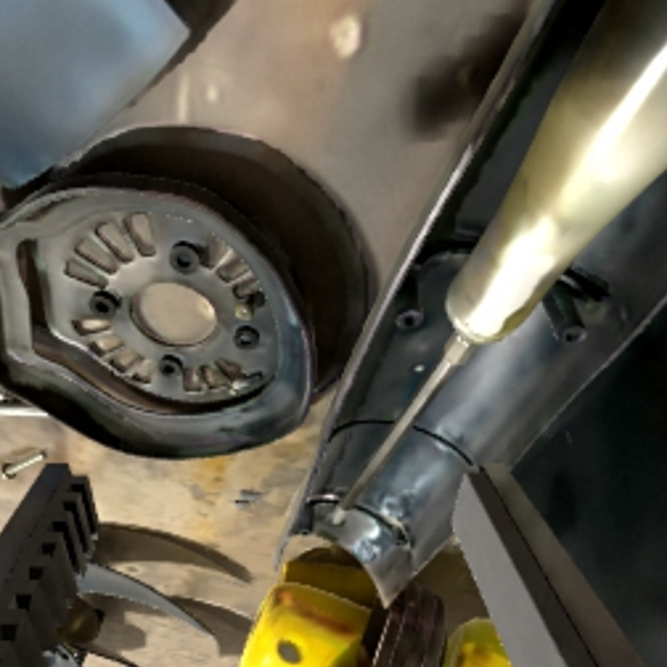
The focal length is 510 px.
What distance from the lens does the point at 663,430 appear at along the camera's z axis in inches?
5.34

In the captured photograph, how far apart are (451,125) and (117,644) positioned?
0.580m

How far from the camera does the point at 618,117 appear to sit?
113 millimetres

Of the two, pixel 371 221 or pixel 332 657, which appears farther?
pixel 332 657

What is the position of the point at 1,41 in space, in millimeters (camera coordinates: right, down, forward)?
(-73, -61, 112)

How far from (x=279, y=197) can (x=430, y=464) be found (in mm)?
131

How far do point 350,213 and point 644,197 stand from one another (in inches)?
2.98

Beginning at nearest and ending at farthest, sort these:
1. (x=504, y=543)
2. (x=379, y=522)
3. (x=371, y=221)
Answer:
(x=504, y=543) → (x=371, y=221) → (x=379, y=522)

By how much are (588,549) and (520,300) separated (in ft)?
0.223

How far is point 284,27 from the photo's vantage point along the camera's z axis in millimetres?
132

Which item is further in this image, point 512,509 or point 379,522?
point 379,522

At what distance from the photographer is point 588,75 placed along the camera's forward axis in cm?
11.5

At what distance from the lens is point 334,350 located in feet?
0.648

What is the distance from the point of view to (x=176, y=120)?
0.143 meters

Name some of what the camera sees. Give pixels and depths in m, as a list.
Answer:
- black cover plate [56, 228]: 0.150 m

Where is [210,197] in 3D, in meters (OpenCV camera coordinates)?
(-0.033, -0.033, 0.135)

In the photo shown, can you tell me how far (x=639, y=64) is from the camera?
0.108 m

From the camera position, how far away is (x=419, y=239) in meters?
0.130
